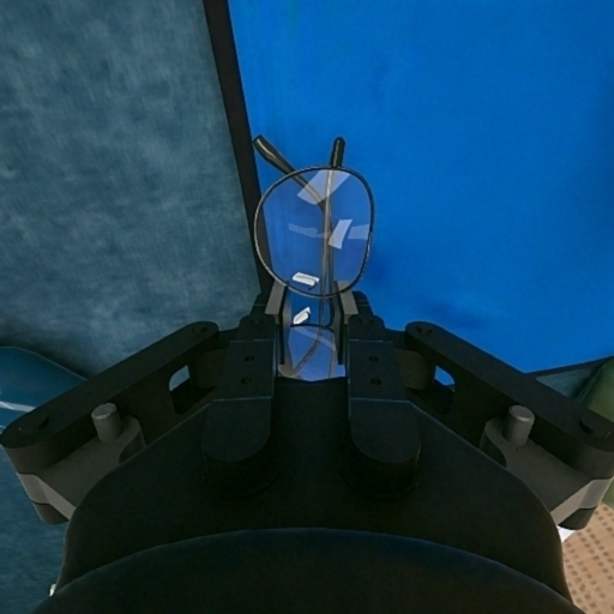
Quick one: depth of the eyeglasses at 305,217 (cm)? Round it. Maybe 13 cm.
How far does the camera sit from point 465,453 (cm)? Round it. 7 cm or so.
depth from camera for point 205,293
In cm, please. Round it. Around 19 cm.
What is the depth value of point 609,59 (cm)? Round it. Point 609,59 sits about 15 cm away.
Next, the distance between the eyeglasses at 305,217 and point 465,453. In cm, please. Round it. ~9 cm
